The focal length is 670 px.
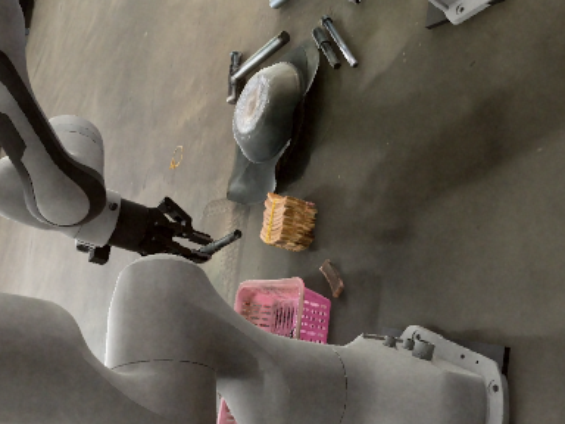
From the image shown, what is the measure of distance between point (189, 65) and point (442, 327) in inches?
46.75

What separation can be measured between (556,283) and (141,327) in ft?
1.403

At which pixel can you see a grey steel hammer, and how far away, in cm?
[261,58], 137.5 cm

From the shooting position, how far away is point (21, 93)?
773 millimetres

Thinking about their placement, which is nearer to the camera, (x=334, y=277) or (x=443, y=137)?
(x=443, y=137)

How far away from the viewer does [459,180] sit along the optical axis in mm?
851

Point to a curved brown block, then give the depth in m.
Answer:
[334, 281], 1.014 m

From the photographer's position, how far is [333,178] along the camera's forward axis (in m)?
1.092

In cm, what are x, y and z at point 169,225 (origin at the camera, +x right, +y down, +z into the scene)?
(-17.9, 2.2, 106.4)

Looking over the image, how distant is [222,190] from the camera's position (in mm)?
1435

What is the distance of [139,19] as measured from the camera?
7.565 ft

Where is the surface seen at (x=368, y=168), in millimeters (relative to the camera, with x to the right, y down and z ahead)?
(131, -66, 1018)

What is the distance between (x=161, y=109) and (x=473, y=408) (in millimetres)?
1399

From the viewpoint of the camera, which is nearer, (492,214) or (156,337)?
(156,337)

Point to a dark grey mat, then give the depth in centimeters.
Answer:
[256, 180], 130.3 centimeters

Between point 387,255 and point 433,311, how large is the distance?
0.405 ft

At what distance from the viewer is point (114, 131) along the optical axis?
2.261 meters

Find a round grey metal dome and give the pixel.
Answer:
[275, 97]

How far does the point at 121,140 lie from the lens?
7.100 ft

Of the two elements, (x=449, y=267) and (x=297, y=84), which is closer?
(x=449, y=267)

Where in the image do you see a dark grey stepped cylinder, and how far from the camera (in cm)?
(230, 239), 104.7 cm

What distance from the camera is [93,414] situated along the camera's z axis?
0.568 m
